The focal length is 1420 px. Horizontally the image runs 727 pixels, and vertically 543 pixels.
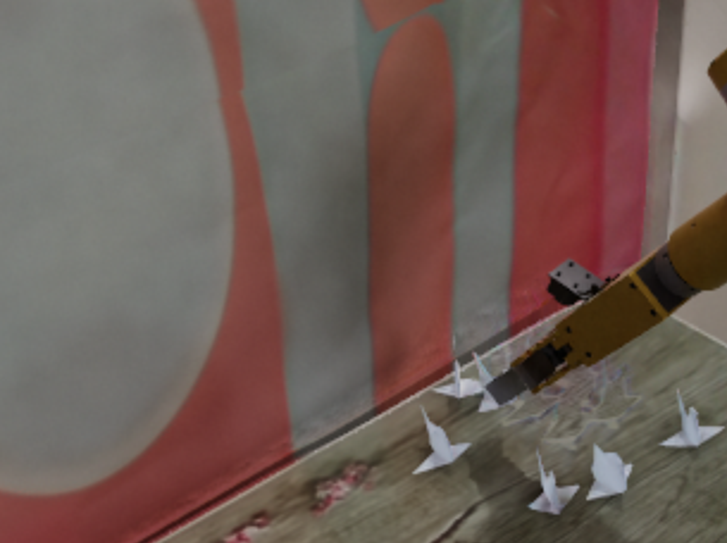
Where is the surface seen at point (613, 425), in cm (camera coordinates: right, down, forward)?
(21.8, 13.5, 126.6)

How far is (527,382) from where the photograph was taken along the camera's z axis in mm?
1129

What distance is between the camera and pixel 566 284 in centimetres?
109.0

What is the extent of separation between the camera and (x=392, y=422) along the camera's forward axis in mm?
1287

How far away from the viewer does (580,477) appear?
1.213 m

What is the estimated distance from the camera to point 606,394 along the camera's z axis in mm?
1301

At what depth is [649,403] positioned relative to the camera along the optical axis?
1287 mm

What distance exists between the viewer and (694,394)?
1294mm

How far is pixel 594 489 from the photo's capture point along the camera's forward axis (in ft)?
3.924

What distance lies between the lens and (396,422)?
1.286m
